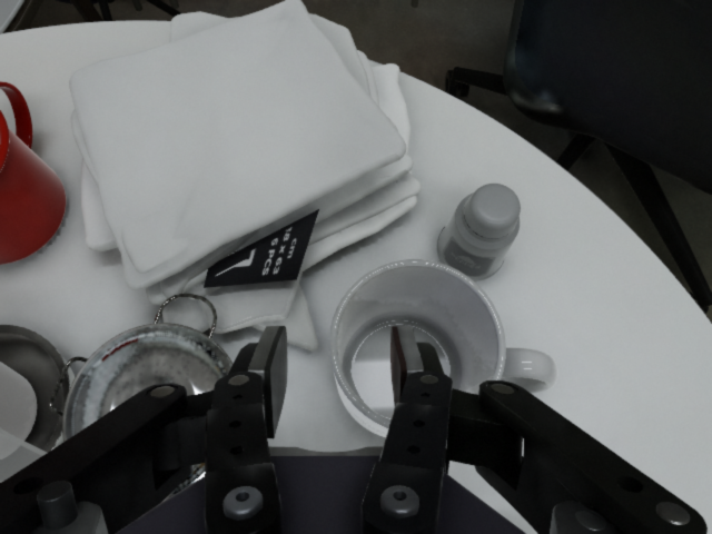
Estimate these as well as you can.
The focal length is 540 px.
[request] In the image from the wrist camera, what shift lines the gripper up on the folded cloth at (227, 94)?
A. left 7.1 centimetres, then up 9.2 centimetres
B. right 7.1 centimetres, then down 9.2 centimetres
C. left 7.1 centimetres, then down 9.2 centimetres
D. right 7.1 centimetres, then up 9.2 centimetres
[reply] A. left 7.1 centimetres, then up 9.2 centimetres
[request] Give me the side offset to the surface at (513, 235), measured from the fingertips.
A. left 9.8 centimetres
B. right 9.8 centimetres
[reply] B. right 9.8 centimetres
[request] Tell me the sideways offset of the surface at (375, 97) relative to the end effector.
[reply] Right 1.9 centimetres.
[request] So is the surface at (369, 169) left of the fingers, or right of them?
A. right
B. left
[reply] A. right
[request] Report the distance the folded cloth at (227, 94) lies ahead of the fingertips along the gripper's heading.
A. 16.0 centimetres
B. 8.6 centimetres
[reply] A. 16.0 centimetres
